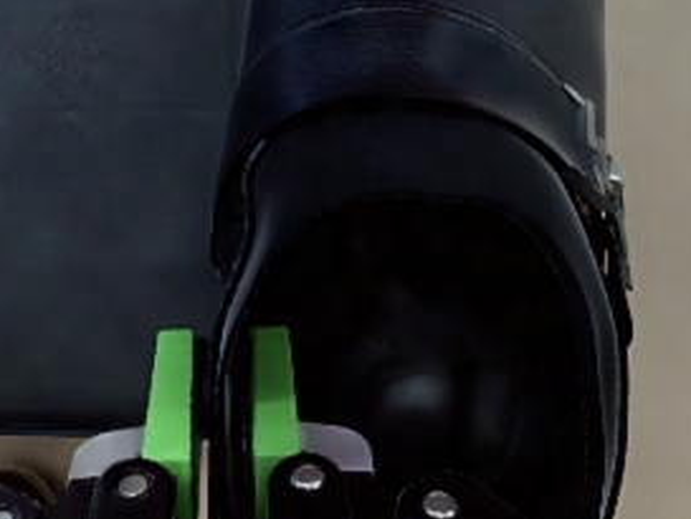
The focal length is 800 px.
Find the distance between pixel [170, 292] and the camera.
27.0 centimeters
distance pixel [186, 302] and pixel [170, 292]
0.6 centimeters
Depth reading at pixel [186, 302]?
27.1 centimeters
Compare the depth of pixel [479, 330] and pixel [67, 408]. Which is farther?
pixel [67, 408]
Am I right that pixel [188, 24] is closer to the camera than pixel [292, 74], or not?
no
distance pixel [479, 330] and pixel [439, 122]
8.1 centimeters
How far is pixel [439, 122] from where the picture was taken?
12.2 centimeters
dist pixel [188, 24] to pixel [67, 408]?
13.9 centimeters
